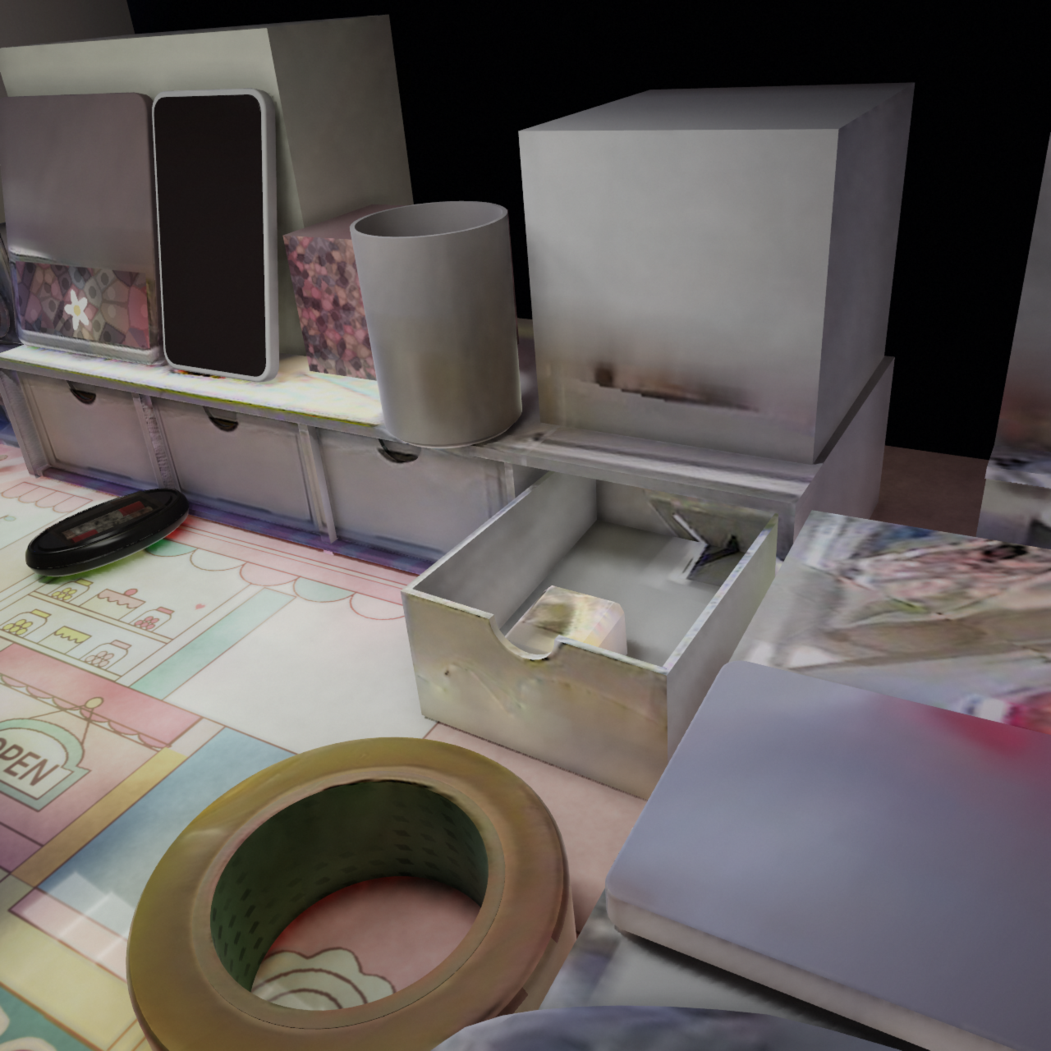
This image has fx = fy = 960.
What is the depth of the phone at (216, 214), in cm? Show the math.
Physical span ≈ 13.9 cm
Edge pixels: (212, 89), (222, 376)
Span in pixels = √((222 − 212)² + (376 − 89)²) = 287 px
Distance from the camera = focal length × physical span ÷ span in pixels = 960 × 13.9 ÷ 287 = 46.5 cm
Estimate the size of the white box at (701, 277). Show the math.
Physical span ≈ 16.1 cm
Edge pixels: (529, 282), (893, 272)
Span in pixels = √((893 − 529)² + (282 − 272)²) = 364 px
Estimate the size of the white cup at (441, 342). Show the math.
Physical span ≈ 10.8 cm
Edge pixels: (426, 202), (453, 447)
Span in pixels = √((453 − 426)² + (447 − 202)²) = 246 px
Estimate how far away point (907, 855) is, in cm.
19.9
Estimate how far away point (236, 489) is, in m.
0.520
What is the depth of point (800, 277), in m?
0.337
